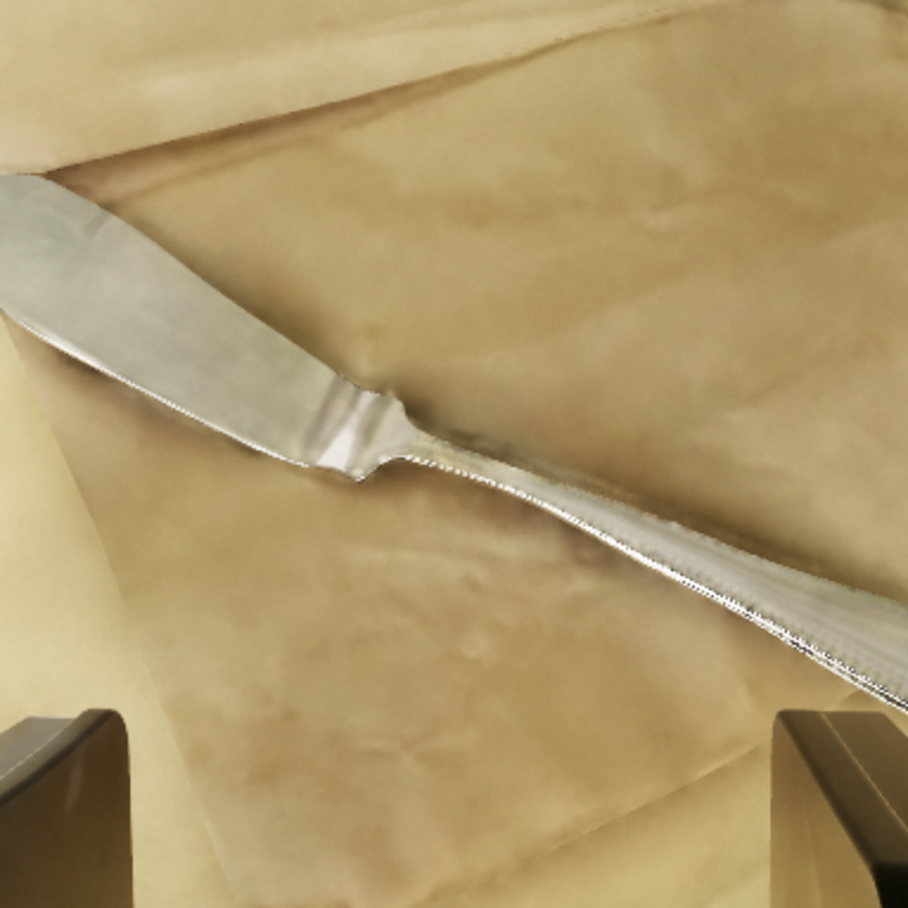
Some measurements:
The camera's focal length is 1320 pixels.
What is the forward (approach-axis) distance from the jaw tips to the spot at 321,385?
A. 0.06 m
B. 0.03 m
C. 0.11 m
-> C.
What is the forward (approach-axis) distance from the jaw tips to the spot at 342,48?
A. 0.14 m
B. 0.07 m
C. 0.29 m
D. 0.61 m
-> A.
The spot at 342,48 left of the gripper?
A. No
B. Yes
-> B.
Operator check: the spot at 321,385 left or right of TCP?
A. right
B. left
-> B.
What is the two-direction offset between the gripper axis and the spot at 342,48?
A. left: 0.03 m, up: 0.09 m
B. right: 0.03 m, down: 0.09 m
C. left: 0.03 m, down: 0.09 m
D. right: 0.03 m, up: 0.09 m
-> A.
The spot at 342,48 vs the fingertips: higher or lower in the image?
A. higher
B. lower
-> A.
